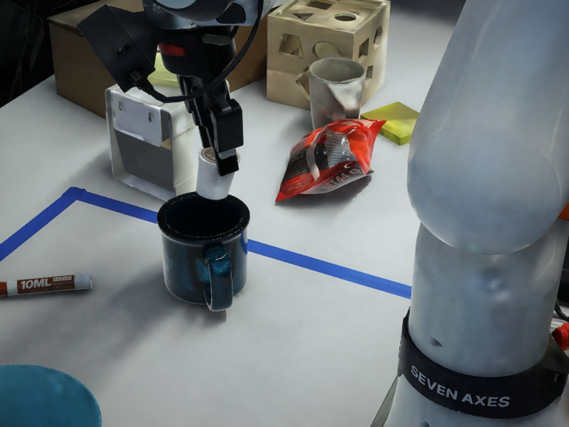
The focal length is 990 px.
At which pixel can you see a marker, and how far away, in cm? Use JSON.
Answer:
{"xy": [36, 285], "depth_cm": 111.6}

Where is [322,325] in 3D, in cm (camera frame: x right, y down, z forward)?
(4.2, 12.3, 108.5)

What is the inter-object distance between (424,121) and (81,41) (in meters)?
0.94

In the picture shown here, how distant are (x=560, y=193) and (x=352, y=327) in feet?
1.72

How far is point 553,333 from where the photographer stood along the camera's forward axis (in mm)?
804

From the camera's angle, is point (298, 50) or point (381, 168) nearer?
point (381, 168)

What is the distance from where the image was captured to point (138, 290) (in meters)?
1.13

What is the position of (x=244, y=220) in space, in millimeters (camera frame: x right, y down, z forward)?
(-44, 8, 1091)

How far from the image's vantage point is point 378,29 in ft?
5.00

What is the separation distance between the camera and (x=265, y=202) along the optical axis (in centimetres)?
129.5

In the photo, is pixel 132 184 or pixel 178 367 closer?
pixel 178 367

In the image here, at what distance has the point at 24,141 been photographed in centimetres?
142.6

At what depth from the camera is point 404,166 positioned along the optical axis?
1.38m

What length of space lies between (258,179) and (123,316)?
32.9 cm

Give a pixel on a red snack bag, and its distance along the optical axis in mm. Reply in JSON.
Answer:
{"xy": [314, 161], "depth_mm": 1277}

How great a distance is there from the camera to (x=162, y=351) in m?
1.05

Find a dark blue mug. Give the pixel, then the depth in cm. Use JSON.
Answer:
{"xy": [208, 233], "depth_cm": 116.5}

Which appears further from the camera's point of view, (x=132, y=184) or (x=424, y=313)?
(x=132, y=184)

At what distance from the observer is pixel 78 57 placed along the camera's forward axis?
4.828 ft

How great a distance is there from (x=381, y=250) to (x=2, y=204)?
0.49 meters
